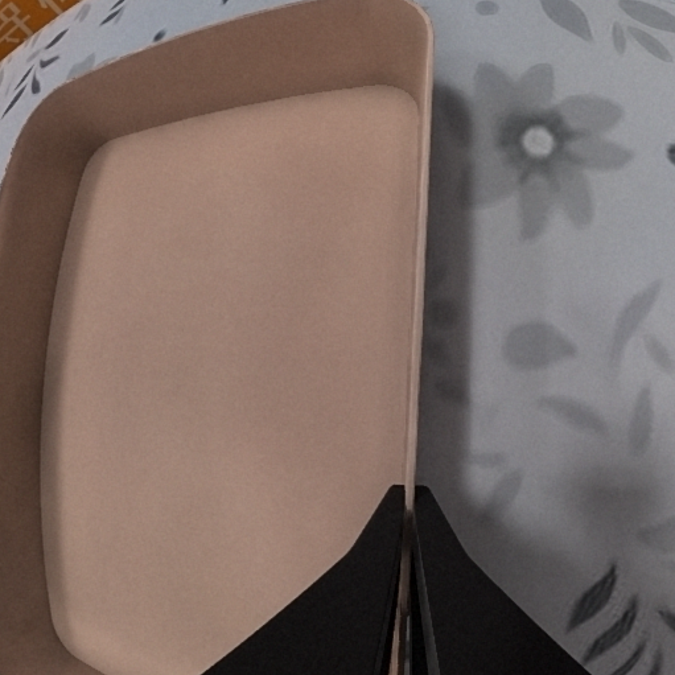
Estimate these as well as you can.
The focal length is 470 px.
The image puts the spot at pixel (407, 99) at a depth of 5.8 in.
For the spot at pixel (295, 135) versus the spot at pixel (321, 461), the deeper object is the spot at pixel (295, 135).
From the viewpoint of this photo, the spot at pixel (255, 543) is 5.6 in away.
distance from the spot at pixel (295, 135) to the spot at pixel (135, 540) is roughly 6.4 in
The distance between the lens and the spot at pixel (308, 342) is 5.7 in.
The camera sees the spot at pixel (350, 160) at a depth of 5.9 in.
